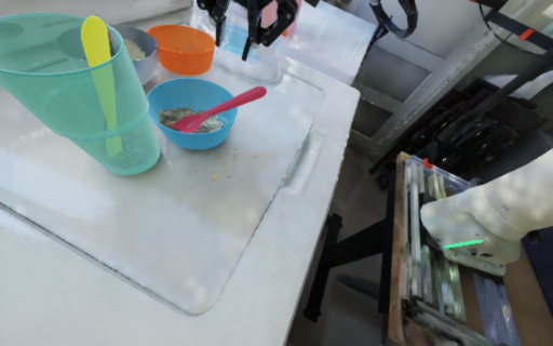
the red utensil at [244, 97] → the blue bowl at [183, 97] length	10.9 cm
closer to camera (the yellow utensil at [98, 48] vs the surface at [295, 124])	The yellow utensil at [98, 48]
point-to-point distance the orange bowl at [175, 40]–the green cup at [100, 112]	33.9 cm
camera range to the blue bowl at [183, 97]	30.2 cm
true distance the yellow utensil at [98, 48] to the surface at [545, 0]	162.8 cm
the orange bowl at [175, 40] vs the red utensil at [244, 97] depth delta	11.5 cm
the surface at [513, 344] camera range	38.9 cm
